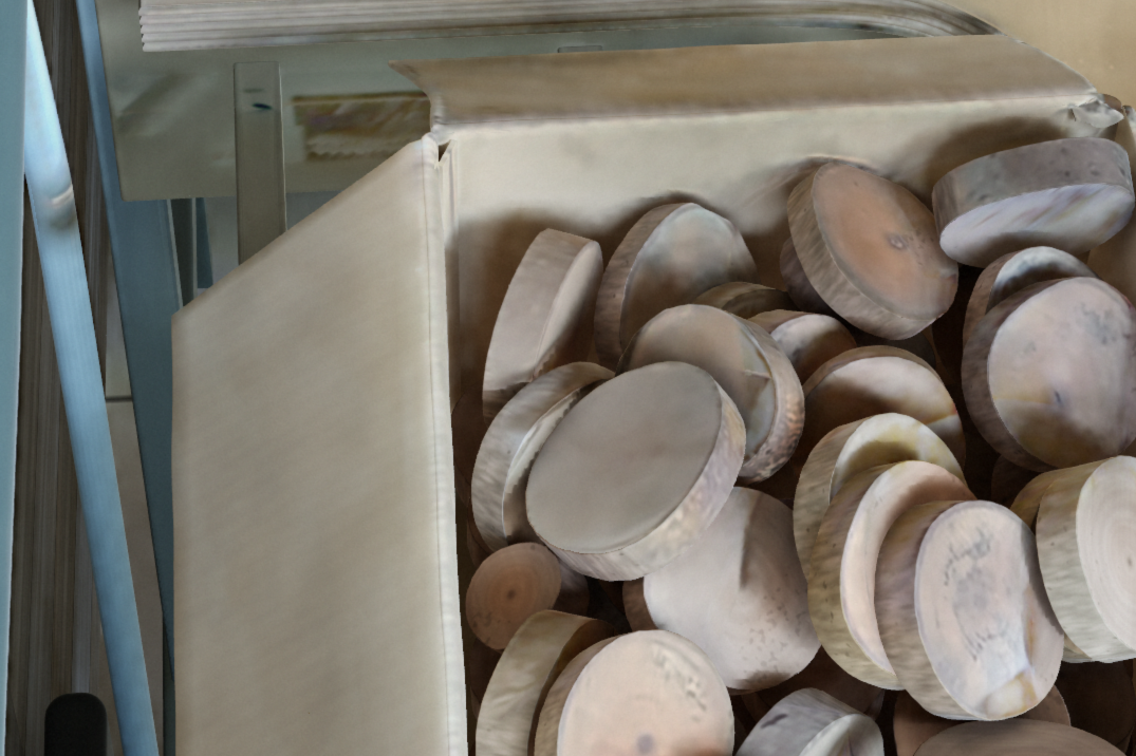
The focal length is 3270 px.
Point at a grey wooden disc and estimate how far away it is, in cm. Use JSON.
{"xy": [678, 467], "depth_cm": 107.1}
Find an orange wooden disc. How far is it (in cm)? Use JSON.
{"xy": [887, 280], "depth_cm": 115.8}
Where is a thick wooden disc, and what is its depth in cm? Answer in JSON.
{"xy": [1042, 191], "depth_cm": 114.9}
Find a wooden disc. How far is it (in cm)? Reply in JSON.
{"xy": [1082, 391], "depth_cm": 113.7}
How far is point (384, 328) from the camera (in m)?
1.114
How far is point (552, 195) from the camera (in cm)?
118.7
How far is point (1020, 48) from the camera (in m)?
1.262
